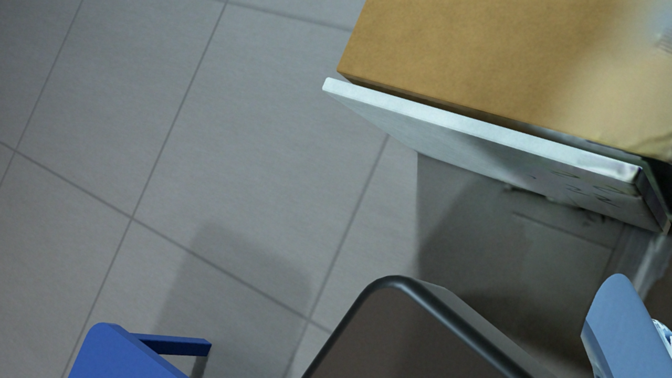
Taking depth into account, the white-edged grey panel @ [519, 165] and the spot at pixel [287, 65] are 0.74 m apart.
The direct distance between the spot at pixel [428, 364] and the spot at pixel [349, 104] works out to 0.40 m.
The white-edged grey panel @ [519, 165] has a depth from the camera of 0.92 m.
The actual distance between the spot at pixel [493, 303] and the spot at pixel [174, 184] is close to 0.85 m.
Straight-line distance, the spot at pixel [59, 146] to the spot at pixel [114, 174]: 0.28 m.
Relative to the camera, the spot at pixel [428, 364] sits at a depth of 0.90 m.
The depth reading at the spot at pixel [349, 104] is 1.01 m.
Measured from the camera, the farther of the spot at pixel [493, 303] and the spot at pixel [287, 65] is the spot at pixel [287, 65].
